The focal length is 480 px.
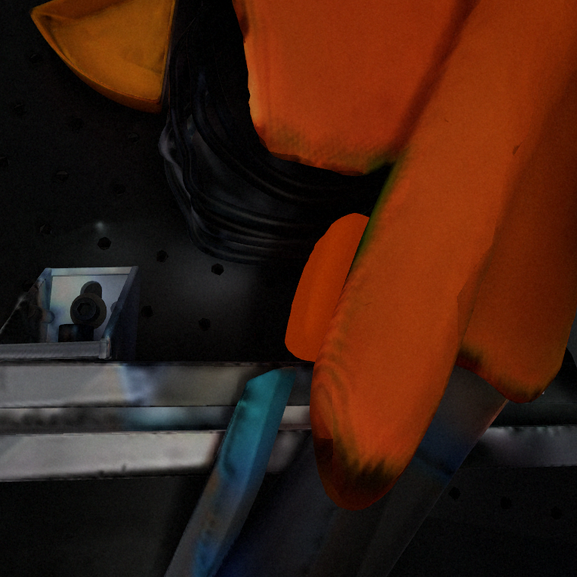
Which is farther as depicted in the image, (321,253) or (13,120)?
(13,120)

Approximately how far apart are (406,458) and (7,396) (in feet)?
0.439

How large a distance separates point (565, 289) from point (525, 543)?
167 mm

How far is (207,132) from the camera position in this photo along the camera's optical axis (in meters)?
0.183

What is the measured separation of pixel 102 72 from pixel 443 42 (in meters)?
0.171

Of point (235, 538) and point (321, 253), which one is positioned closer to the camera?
point (321, 253)

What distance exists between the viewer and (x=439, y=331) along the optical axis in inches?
3.66

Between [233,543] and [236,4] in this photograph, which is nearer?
[236,4]

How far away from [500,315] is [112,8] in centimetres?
21.6

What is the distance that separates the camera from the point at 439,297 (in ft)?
0.302

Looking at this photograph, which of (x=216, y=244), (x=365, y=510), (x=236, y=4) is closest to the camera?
(x=236, y=4)

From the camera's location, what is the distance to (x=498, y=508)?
0.726ft

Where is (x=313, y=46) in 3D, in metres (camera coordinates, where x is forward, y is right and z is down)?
(0.093, 0.005, -0.046)

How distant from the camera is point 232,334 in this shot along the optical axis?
0.215m

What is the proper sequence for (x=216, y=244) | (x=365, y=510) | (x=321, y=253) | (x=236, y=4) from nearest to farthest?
(x=236, y=4), (x=321, y=253), (x=365, y=510), (x=216, y=244)

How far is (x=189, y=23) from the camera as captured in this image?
0.232 metres

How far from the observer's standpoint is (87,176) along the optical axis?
0.216m

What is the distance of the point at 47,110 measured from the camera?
8.56 inches

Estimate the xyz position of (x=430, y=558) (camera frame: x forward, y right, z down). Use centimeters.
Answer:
(22.4, 6.6, 12.5)

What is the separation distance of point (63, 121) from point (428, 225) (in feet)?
0.626

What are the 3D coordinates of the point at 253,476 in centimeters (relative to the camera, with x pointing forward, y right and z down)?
(16.0, -1.2, 6.2)

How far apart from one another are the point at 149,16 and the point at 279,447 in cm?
19.9

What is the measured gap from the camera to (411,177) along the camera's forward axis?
0.094 m
